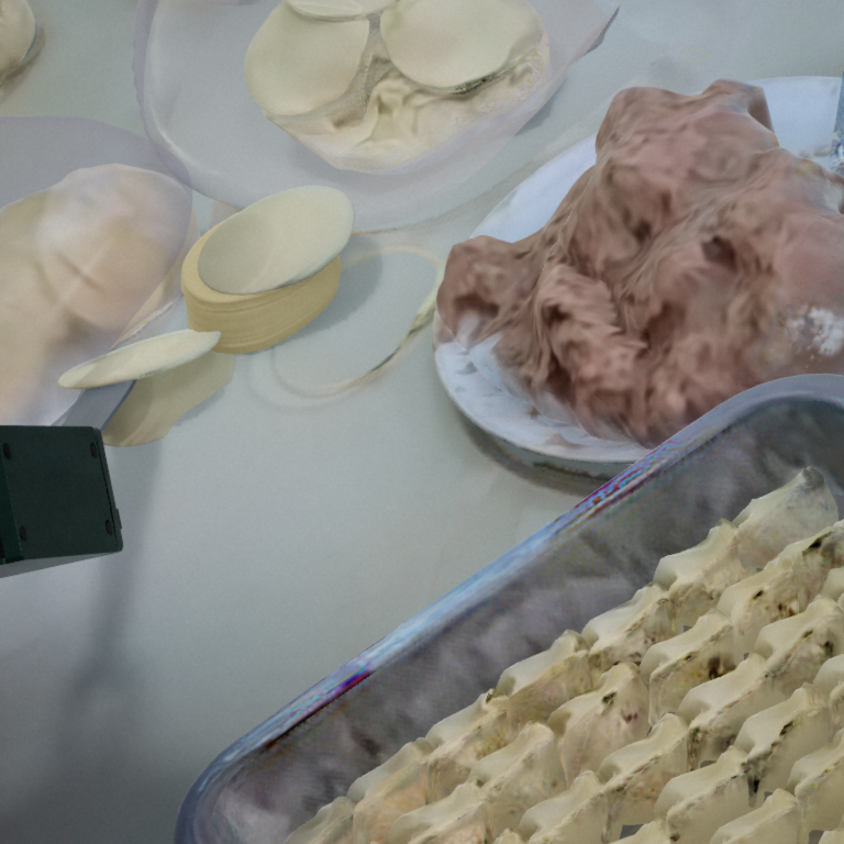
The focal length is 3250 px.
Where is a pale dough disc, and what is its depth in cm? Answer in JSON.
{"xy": [148, 365], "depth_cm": 135.2}
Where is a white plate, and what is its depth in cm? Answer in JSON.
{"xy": [521, 423], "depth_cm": 125.0}
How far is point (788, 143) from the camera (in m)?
1.34
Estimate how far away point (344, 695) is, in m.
1.12
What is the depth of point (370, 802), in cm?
109.7
